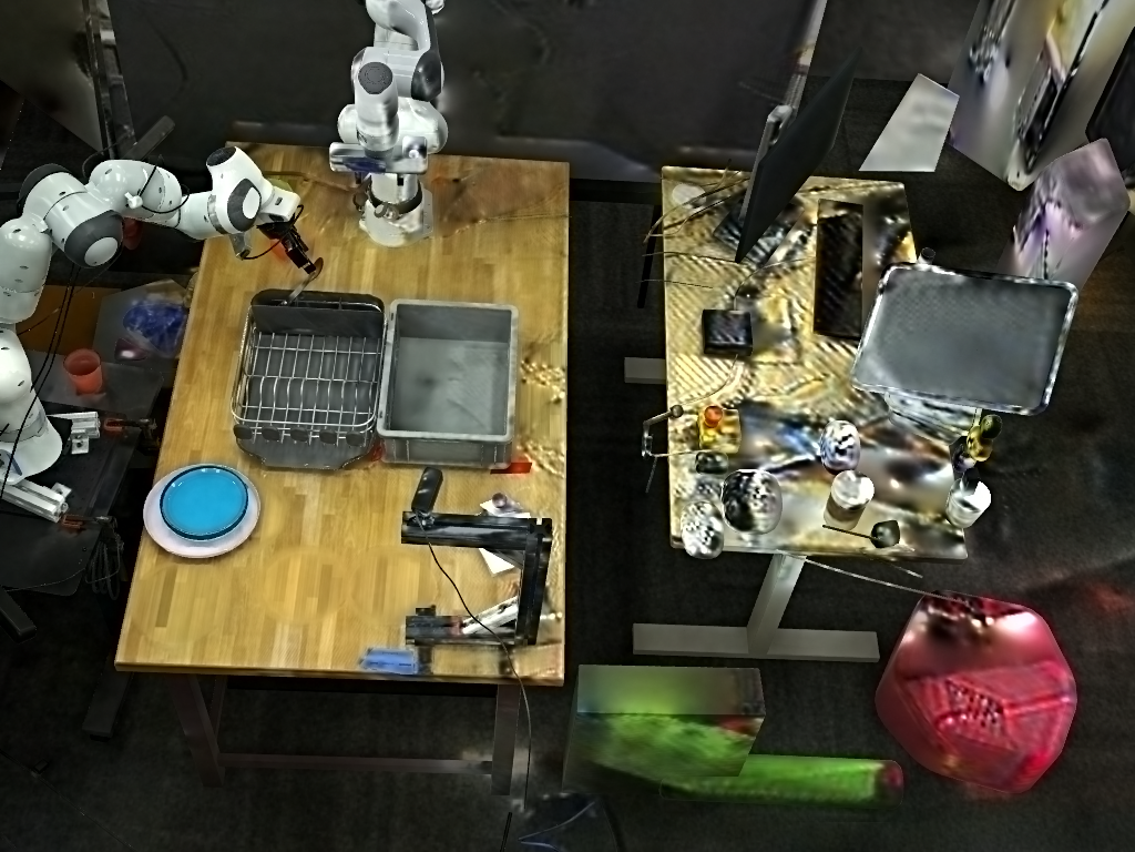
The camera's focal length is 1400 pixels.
Does the width of the bright blue plate seen at [188, 503] exceed 0.35 meters? Answer: No.
will need to grip the grey plastic bin seen at [472, 345], how wide is it
(in metres) Answer: About 0.30 meters.
Estimate how far from the lens the bright blue plate seen at [188, 503] is. (in metres) Answer: About 2.99 meters.
How much distance separates the camera from the dish rack seen at [302, 382]? (in metres) Answer: About 3.15 meters.
